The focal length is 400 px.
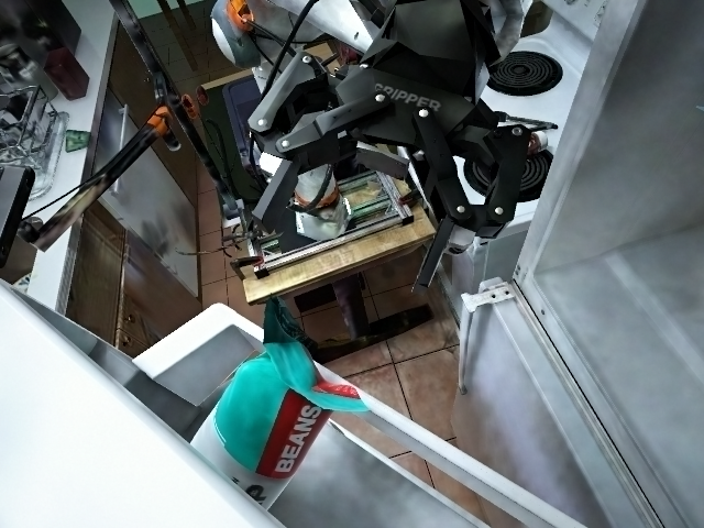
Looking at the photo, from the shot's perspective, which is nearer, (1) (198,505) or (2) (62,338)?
(1) (198,505)

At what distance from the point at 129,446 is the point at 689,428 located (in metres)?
0.62

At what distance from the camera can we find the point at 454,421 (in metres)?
1.41

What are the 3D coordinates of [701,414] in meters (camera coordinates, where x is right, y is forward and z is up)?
(0.429, 0.494, -0.184)

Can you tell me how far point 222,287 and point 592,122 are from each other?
1935 millimetres

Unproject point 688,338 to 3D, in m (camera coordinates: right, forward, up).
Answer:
(0.448, 0.536, -0.099)

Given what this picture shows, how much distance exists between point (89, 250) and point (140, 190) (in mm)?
526

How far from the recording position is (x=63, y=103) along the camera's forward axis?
1.55m

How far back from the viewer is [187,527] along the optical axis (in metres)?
0.10

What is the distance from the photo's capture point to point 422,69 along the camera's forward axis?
0.735ft

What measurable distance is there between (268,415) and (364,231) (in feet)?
3.46

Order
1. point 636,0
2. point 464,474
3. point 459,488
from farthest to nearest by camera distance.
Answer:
point 459,488 → point 636,0 → point 464,474

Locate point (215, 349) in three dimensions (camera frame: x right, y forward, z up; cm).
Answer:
(-8.9, 26.0, -5.5)

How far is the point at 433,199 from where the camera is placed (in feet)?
0.75

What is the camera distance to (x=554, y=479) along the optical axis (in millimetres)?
626

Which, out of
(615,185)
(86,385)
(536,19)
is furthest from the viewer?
(536,19)

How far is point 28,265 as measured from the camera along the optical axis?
4.429ft

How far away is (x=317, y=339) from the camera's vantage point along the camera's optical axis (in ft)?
6.06

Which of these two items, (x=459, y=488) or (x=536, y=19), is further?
(x=536, y=19)

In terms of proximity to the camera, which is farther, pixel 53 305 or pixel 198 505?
pixel 53 305

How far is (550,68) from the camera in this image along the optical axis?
129.5 cm

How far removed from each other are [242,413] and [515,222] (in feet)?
3.07

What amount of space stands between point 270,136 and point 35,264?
1192 millimetres
